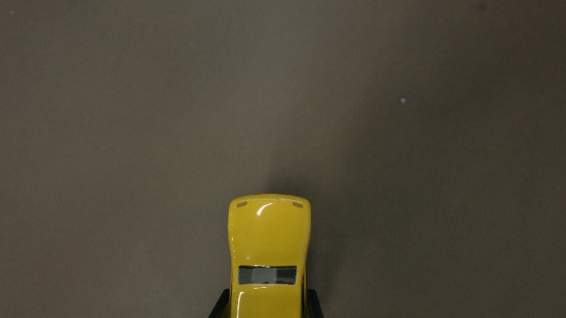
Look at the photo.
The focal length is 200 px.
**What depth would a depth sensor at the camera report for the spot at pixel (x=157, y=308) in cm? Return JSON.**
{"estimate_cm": 15.4}

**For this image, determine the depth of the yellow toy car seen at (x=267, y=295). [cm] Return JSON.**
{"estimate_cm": 8.9}

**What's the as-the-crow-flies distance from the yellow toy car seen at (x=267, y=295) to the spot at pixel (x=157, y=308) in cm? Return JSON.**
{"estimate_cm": 12.4}

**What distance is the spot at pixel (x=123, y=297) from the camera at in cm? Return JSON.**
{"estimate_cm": 15.5}

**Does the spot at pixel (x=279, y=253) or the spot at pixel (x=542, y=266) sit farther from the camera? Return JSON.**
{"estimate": "spot at pixel (x=542, y=266)"}

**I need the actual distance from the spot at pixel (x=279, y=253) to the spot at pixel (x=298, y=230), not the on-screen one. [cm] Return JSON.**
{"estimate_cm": 1.5}

